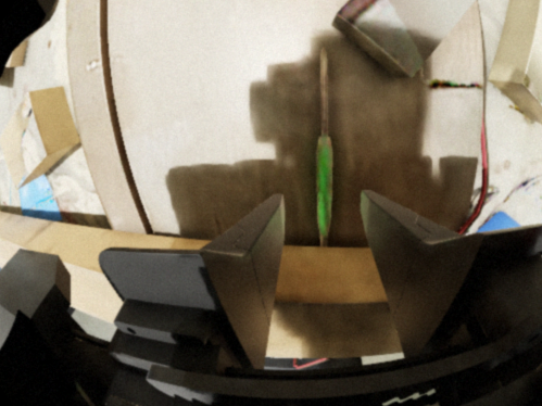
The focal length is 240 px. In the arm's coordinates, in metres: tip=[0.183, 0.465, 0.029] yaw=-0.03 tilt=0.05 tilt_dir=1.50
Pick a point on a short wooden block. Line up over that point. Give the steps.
Short wooden block: pixel (51, 124)
Going straight down, the gripper lands at: (320, 191)
Offset right in the picture ~ -0.184 m
Offset up in the picture ~ 0.065 m
Picture right, in the arm's axes = (cos(yaw), sin(yaw)) = (cos(-0.03), sin(-0.03)) = (1.000, -0.030)
Picture up, in the arm's axes = (-sin(yaw), cos(yaw)) = (0.030, 1.000)
Move = offset right * picture right + offset up * picture up = -0.184 * (1.000, -0.030) + 0.065 * (0.030, 1.000) = (-0.182, 0.071) m
Goal = tip + move = (0.183, 0.465) + (-0.182, 0.071) = (0.001, 0.536) m
Distance to move = sqrt((-0.182)**2 + 0.071**2) = 0.195 m
Already lined up (within 0.02 m)? 0.195 >= 0.02, so no
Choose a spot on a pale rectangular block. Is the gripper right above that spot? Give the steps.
Pale rectangular block: pixel (530, 65)
Going straight down, the gripper lands at: (320, 191)
Offset right in the picture ~ 0.126 m
Offset up in the picture ~ 0.080 m
Picture right, in the arm's axes = (cos(yaw), sin(yaw)) = (cos(-0.03), sin(-0.03)) = (1.000, -0.030)
Picture up, in the arm's axes = (-sin(yaw), cos(yaw)) = (0.030, 1.000)
Move = offset right * picture right + offset up * picture up = 0.126 * (1.000, -0.030) + 0.080 * (0.030, 1.000) = (0.128, 0.076) m
Goal = tip + move = (0.183, 0.465) + (0.128, 0.076) = (0.311, 0.541) m
Distance to move = sqrt(0.128**2 + 0.076**2) = 0.149 m
Lined up (within 0.02 m)? 0.149 >= 0.02, so no
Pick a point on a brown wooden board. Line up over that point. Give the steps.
Brown wooden board: pixel (101, 106)
Going straight down, the gripper lands at: (320, 191)
Offset right in the picture ~ -0.123 m
Offset up in the picture ~ 0.061 m
Picture right, in the arm's axes = (cos(yaw), sin(yaw)) = (cos(-0.03), sin(-0.03)) = (1.000, -0.030)
Picture up, in the arm's axes = (-sin(yaw), cos(yaw)) = (0.030, 1.000)
Move = offset right * picture right + offset up * picture up = -0.123 * (1.000, -0.030) + 0.061 * (0.030, 1.000) = (-0.121, 0.065) m
Goal = tip + move = (0.183, 0.465) + (-0.121, 0.065) = (0.062, 0.530) m
Distance to move = sqrt((-0.121)**2 + 0.065**2) = 0.137 m
Already lined up (within 0.02 m)? 0.137 >= 0.02, so no
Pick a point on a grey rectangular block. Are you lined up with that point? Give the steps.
Grey rectangular block: pixel (404, 37)
Going straight down, the gripper lands at: (320, 191)
Offset right in the picture ~ 0.037 m
Offset up in the picture ~ 0.075 m
Picture right, in the arm's axes = (cos(yaw), sin(yaw)) = (cos(-0.03), sin(-0.03)) = (1.000, -0.030)
Picture up, in the arm's axes = (-sin(yaw), cos(yaw)) = (0.030, 1.000)
Move = offset right * picture right + offset up * picture up = 0.037 * (1.000, -0.030) + 0.075 * (0.030, 1.000) = (0.039, 0.074) m
Goal = tip + move = (0.183, 0.465) + (0.039, 0.074) = (0.222, 0.539) m
Distance to move = sqrt(0.039**2 + 0.074**2) = 0.084 m
Lined up (within 0.02 m)? 0.084 >= 0.02, so no
